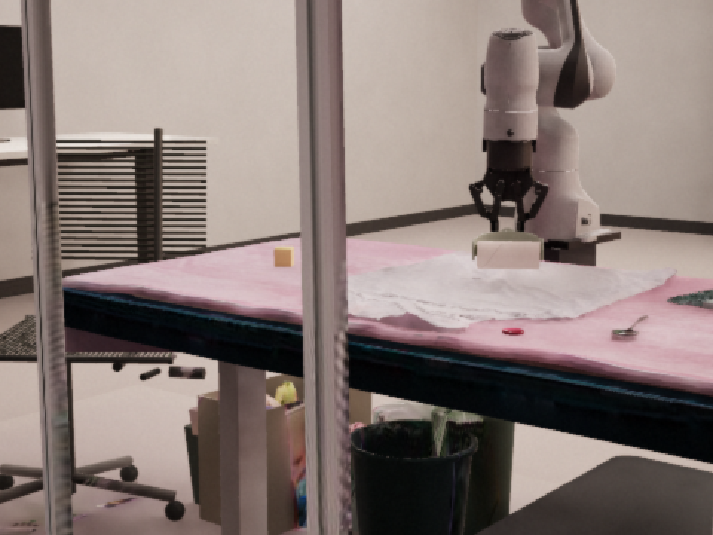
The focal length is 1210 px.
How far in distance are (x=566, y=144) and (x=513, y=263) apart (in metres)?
0.559

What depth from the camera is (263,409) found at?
228.2 centimetres

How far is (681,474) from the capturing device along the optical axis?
274.3 centimetres

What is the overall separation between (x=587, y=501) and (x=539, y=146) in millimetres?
769

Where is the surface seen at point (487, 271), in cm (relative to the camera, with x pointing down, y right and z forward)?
(0.6, 22.8, 209.9)

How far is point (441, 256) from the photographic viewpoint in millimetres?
2234

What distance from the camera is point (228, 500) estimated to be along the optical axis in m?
2.271

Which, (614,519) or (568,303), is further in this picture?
(614,519)

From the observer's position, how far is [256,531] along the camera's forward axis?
2.301 meters

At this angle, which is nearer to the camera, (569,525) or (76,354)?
(569,525)

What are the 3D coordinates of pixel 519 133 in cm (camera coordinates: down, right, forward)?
(-21.7, 26.3, 195.0)

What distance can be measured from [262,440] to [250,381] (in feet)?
0.414

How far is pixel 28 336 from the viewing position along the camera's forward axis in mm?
2768

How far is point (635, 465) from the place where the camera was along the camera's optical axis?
280.4 cm

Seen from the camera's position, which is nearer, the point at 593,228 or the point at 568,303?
the point at 568,303

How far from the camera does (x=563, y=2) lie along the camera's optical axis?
2.057m

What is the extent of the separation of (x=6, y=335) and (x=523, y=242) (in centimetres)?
138.7
